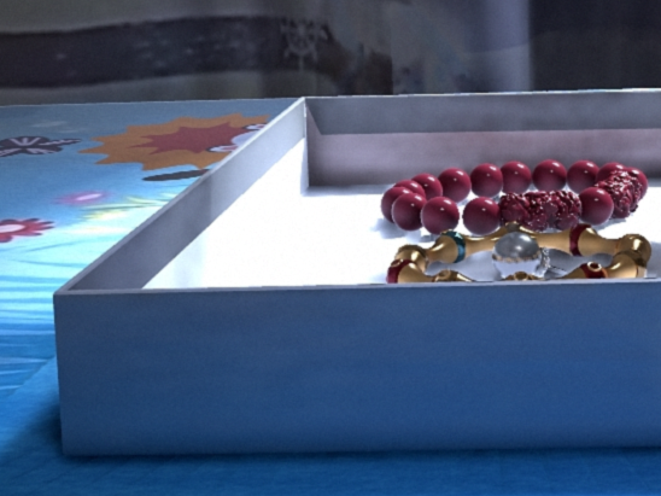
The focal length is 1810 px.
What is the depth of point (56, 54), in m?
1.005
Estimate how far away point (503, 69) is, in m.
1.131
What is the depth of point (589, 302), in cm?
35.0
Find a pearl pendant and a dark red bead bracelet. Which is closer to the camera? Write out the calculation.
Pearl pendant: pixel (513, 260), depth: about 48.6 cm
Dark red bead bracelet: pixel (623, 199), depth: about 56.7 cm
Comparison: 48.6 < 56.7
Closer: pearl pendant
